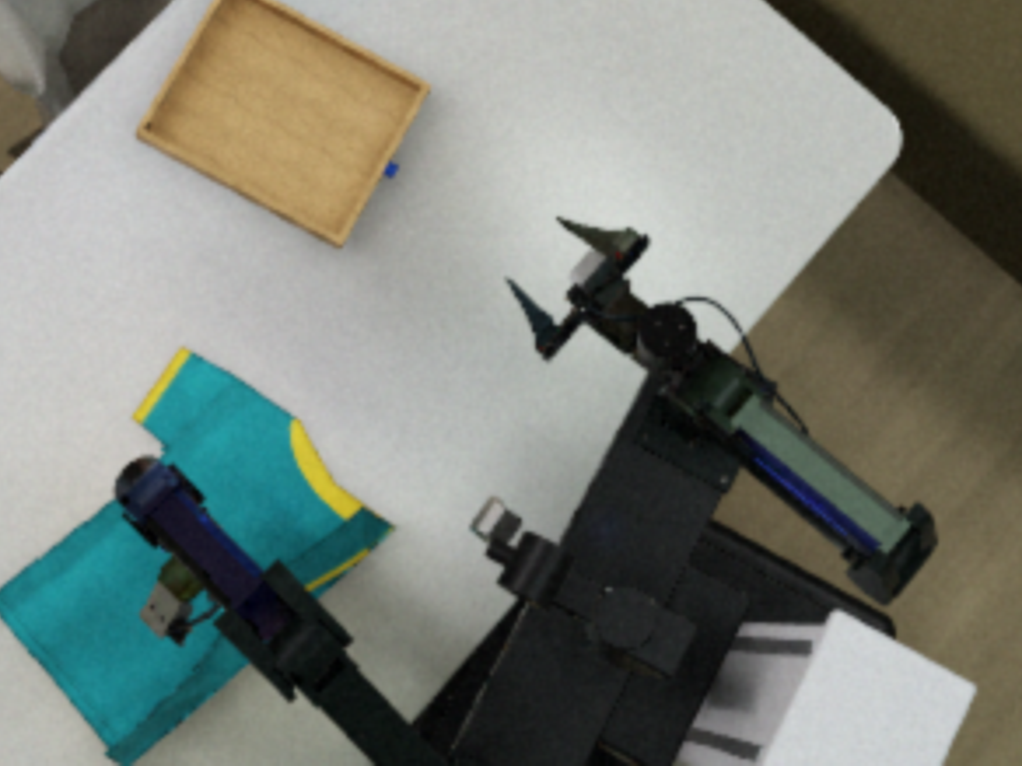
- From this photo, how wide is the box? A rough figure will do.
- 1 foot
- how far away is the box from the camera in this shot
A rough figure will do.
- 8 feet
